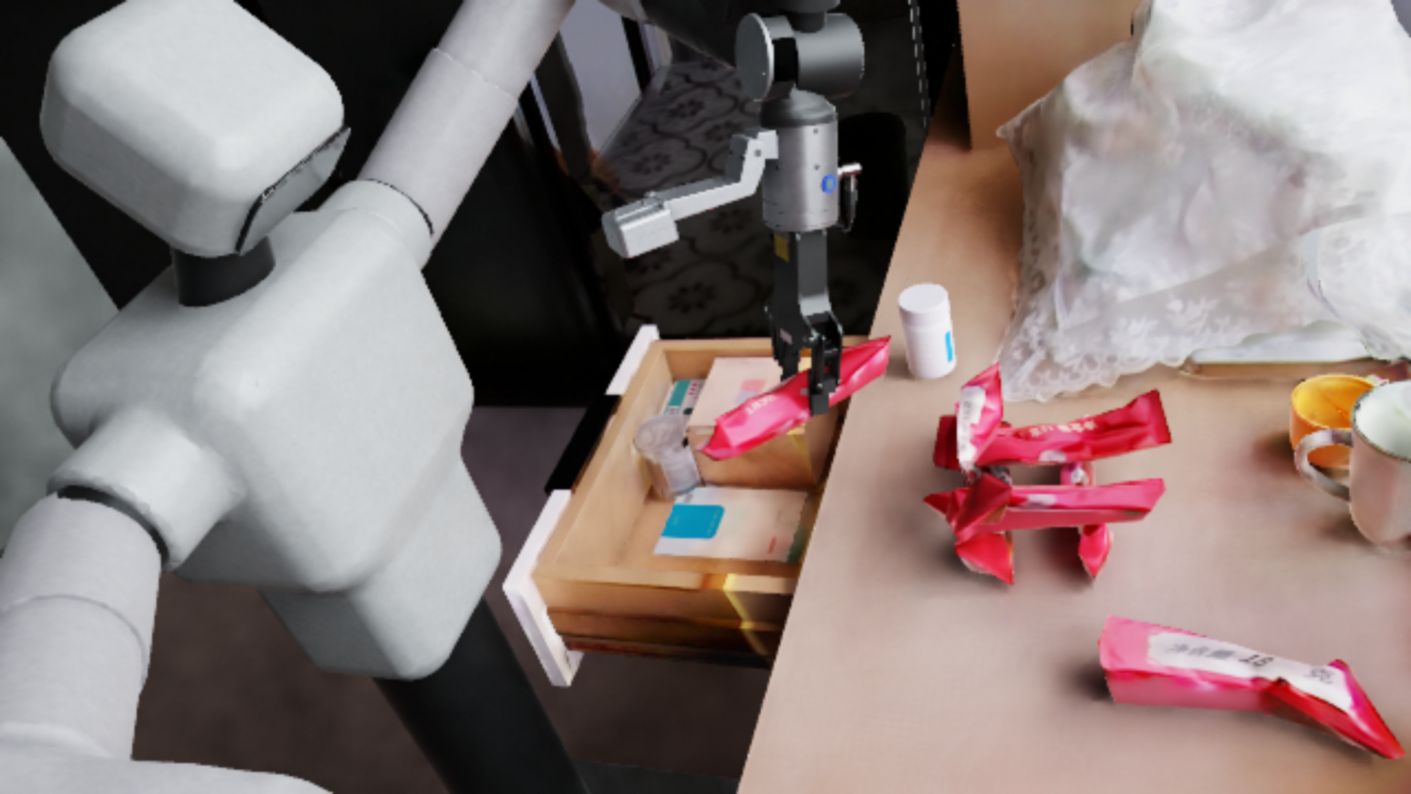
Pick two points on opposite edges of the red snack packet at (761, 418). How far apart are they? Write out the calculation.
Real size ≈ 9.8 cm
Edge pixels: (698, 452), (806, 395)
Size in pixels = √((806 − 698)² + (452 − 395)²) = 122 px
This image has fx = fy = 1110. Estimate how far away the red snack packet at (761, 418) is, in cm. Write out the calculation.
Distance = focal length × real size / size in pixels = 1110 × 9.8 / 122 = 89.2 cm
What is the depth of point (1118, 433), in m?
0.88
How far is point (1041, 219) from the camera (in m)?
1.16
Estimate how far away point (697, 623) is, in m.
1.00
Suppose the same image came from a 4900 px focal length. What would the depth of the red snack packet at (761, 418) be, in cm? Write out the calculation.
Distance = focal length × real size / size in pixels = 4900 × 9.8 / 122 = 393.6 cm
